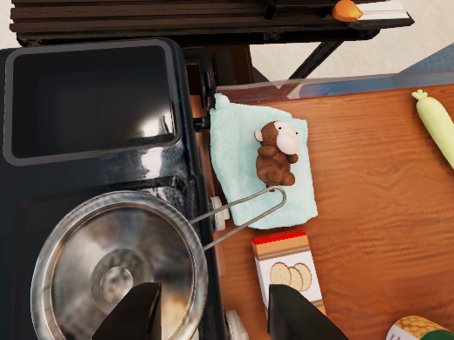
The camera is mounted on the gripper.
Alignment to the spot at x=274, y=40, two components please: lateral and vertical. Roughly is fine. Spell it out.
Right: nine centimetres and up: twenty-three centimetres
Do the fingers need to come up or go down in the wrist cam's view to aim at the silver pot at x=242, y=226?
Up
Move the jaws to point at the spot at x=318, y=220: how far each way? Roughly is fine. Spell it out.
Right: eleven centimetres and up: one centimetre
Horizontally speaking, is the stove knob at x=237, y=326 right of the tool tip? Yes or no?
Yes
